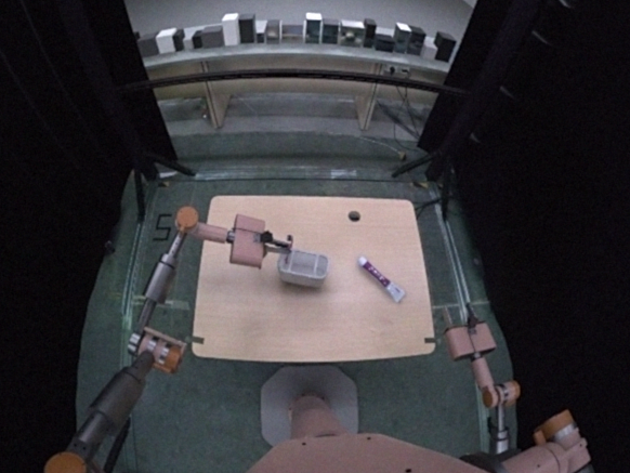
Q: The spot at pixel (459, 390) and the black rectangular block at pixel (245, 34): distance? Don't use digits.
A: two hundred fifty-one centimetres
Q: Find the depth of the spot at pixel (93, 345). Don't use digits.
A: one hundred twenty-four centimetres
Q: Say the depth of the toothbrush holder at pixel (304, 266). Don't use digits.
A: ninety-five centimetres
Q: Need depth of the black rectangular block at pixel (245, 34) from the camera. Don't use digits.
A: one hundred forty-four centimetres
